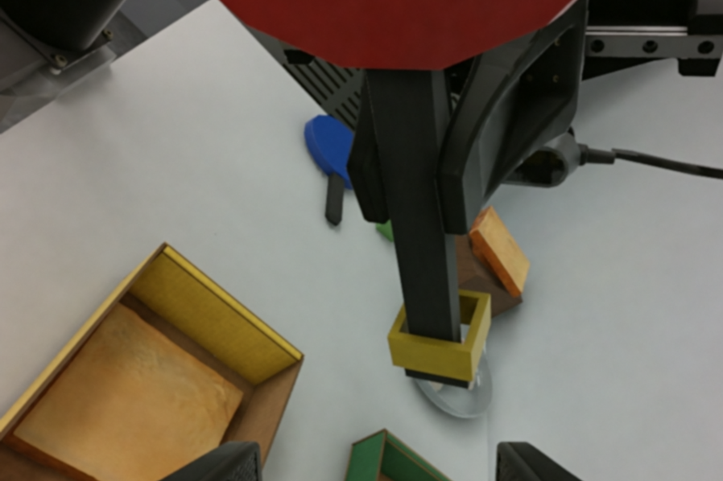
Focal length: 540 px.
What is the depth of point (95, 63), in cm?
47.7
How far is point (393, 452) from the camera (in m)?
0.51
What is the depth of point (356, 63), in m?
0.11
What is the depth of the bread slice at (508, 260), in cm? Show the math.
Physical span ≈ 11.8 cm
Opposite edges: (479, 218), (524, 284)
Span in the image = √((524 − 479)² + (284 − 218)²) = 80 px
Depth = focal length × physical span / span in the image = 540 × 11.8 / 80 = 79.7 cm
